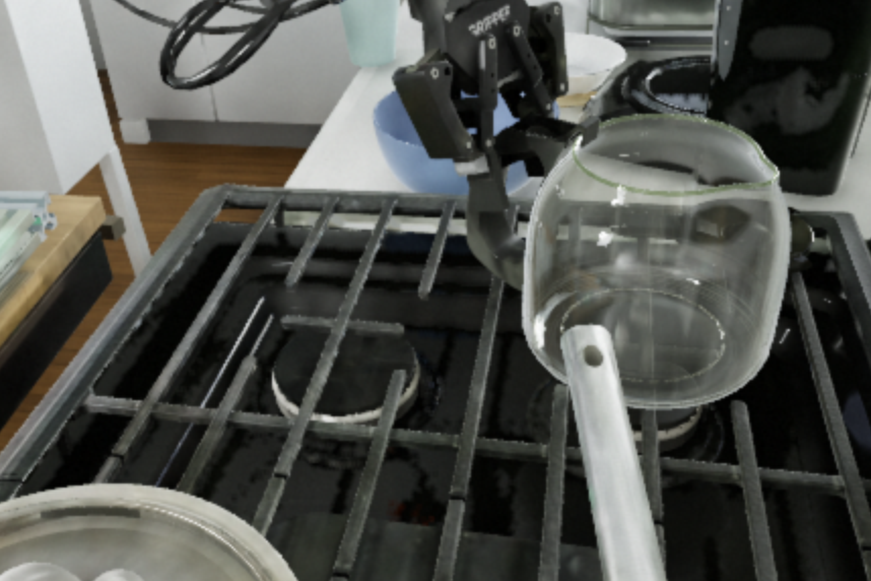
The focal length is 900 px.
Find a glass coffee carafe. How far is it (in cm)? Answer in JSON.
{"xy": [604, 226], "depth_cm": 47.7}
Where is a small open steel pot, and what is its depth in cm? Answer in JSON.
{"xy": [640, 565], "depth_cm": 33.8}
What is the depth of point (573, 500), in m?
0.56
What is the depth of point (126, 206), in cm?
221.7
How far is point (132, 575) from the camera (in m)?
0.33
